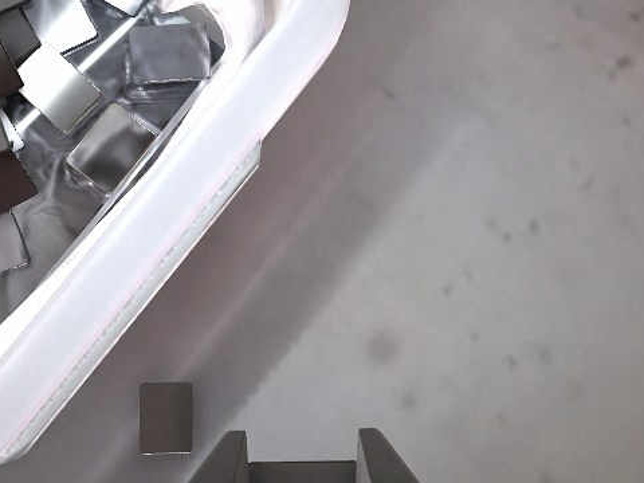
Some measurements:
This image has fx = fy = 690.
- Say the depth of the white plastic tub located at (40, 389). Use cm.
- around 12 cm
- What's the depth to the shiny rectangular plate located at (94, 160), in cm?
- around 17 cm
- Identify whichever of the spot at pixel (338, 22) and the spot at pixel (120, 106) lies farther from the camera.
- the spot at pixel (120, 106)
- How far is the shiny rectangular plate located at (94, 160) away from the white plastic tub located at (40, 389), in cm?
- around 7 cm
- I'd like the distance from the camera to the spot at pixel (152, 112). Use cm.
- around 17 cm
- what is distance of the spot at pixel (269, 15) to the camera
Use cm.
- around 16 cm
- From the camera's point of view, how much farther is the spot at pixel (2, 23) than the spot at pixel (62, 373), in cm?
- around 5 cm
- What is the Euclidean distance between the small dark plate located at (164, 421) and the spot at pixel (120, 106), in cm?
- around 8 cm
